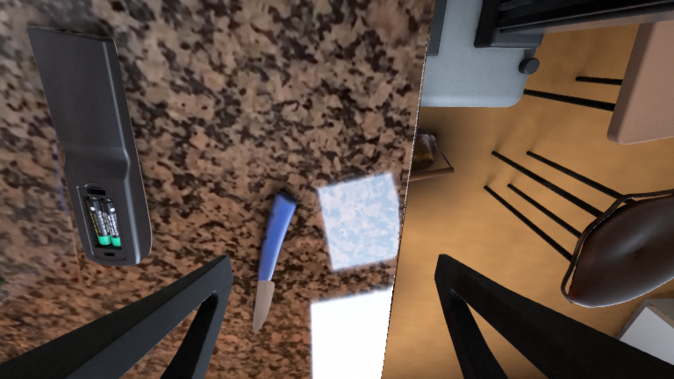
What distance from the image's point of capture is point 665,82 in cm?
50.5

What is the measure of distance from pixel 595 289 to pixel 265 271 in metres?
0.816

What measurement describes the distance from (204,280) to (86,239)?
0.689 ft

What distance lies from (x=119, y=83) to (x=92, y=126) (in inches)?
1.44

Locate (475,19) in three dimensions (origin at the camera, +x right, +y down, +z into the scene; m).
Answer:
(0.356, -0.437, 0.672)

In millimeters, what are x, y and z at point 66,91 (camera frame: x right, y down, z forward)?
(-181, -66, 175)

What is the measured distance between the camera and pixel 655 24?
462 millimetres

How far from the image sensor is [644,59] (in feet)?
1.596

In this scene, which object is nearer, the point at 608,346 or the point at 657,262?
the point at 608,346

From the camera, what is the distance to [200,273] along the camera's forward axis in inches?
3.56

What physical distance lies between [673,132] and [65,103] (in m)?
0.970

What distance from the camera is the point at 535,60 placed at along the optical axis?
2.267 feet

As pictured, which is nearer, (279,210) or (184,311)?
(184,311)

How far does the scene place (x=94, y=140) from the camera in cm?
18.9

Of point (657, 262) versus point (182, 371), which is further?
point (657, 262)

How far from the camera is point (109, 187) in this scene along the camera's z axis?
0.203 metres

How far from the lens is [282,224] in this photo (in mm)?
239
